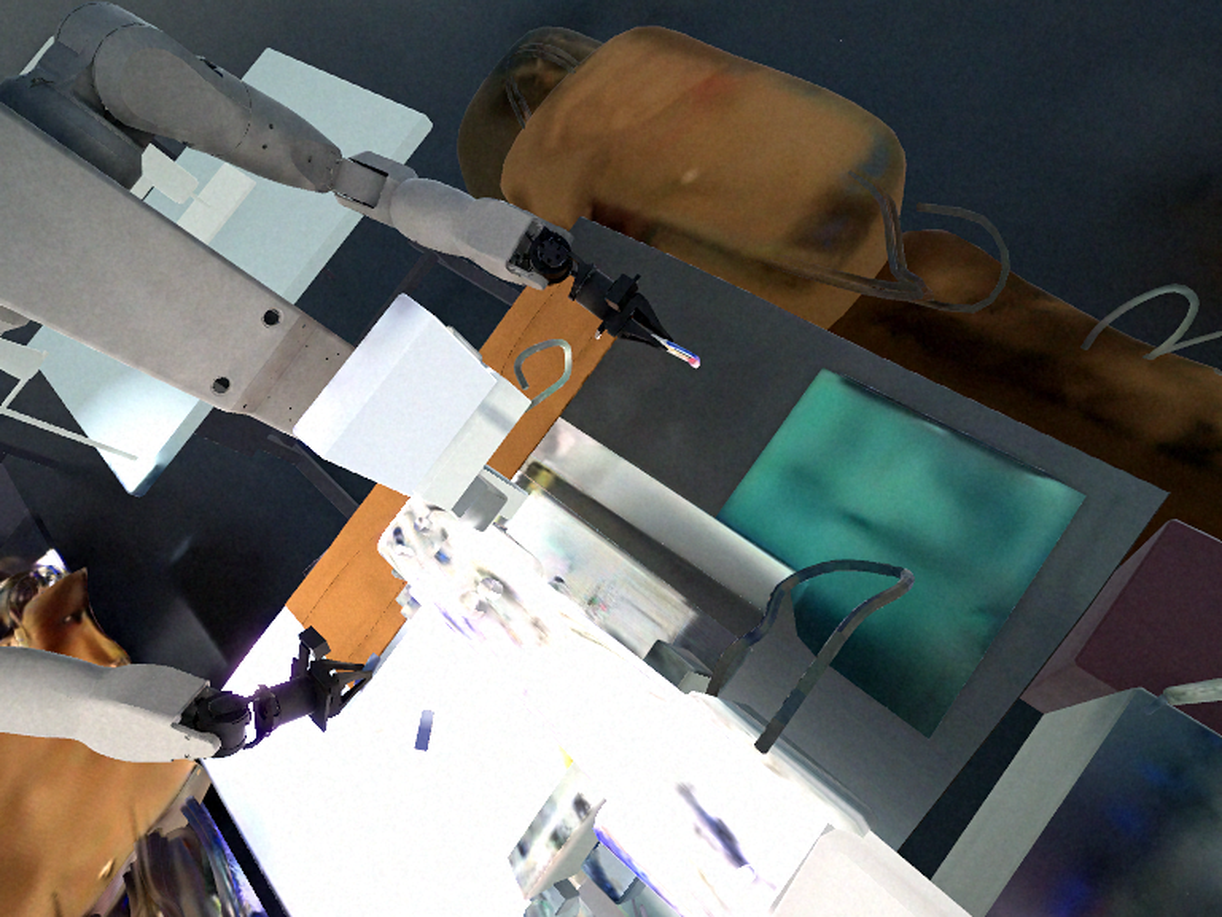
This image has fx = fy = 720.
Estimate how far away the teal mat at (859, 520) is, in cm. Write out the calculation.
Real size ≈ 37.6 cm
Edge pixels: (759, 455), (1008, 617)
Size in pixels = √((1008 − 759)² + (617 − 455)²) = 297 px
Distance = focal length × real size / size in pixels = 720 × 37.6 / 297 = 91.2 cm
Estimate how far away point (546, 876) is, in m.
0.836
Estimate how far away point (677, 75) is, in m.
1.626
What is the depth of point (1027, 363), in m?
1.368
